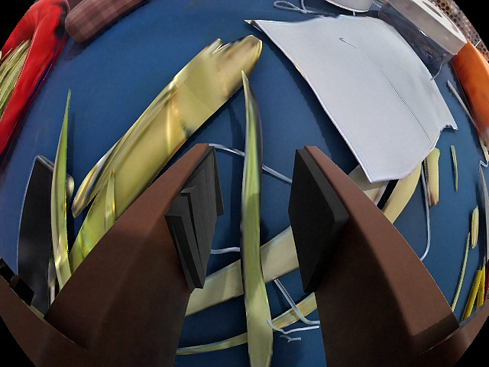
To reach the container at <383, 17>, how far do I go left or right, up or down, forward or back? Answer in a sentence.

Getting the fingertips onto the container at <383, 17> requires moving 15.6 cm to the right, 14.6 cm up and 15.3 cm forward.

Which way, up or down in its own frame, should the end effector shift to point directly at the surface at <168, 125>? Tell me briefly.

Shift up.

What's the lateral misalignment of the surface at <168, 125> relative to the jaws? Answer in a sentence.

The sideways correction needed to align the end effector with the surface at <168, 125> is 4.6 cm to the left.

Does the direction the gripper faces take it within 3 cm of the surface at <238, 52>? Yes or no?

no

